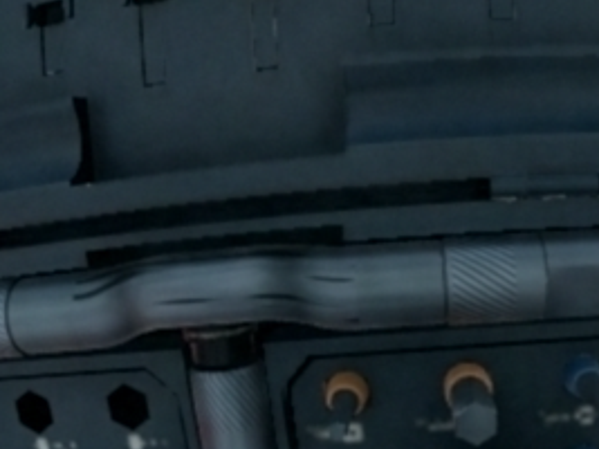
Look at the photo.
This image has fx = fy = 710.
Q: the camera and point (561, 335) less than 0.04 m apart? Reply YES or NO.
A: NO.
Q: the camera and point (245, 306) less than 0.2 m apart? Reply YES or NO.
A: YES.
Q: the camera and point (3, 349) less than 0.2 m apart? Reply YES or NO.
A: YES.
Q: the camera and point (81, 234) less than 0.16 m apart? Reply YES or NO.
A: YES.
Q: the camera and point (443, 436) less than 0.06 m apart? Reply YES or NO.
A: NO.
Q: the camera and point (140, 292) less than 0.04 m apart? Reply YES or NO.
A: NO.
